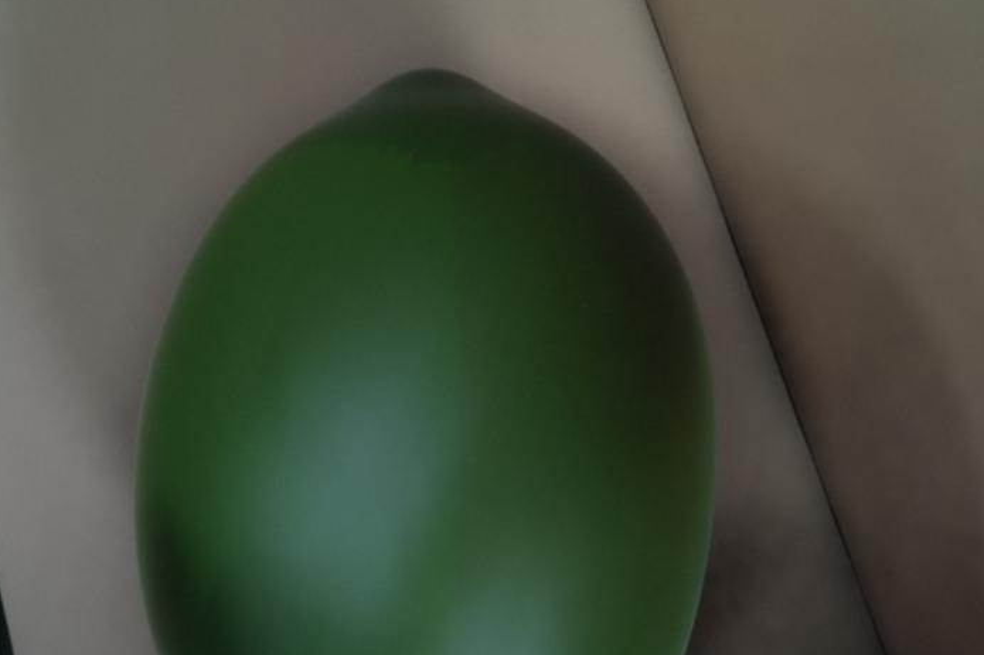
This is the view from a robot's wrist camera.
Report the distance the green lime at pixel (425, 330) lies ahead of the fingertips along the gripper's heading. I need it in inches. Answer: 0.7 in in the pointing direction.
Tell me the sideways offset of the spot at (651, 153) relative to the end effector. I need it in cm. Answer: It's 2.7 cm to the right.
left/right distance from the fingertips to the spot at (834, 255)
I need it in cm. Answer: Around 4.5 cm to the right.
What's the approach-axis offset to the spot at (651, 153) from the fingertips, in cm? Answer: 8.5 cm from the fingertips.
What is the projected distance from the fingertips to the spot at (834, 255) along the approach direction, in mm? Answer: Approx. 62 mm.
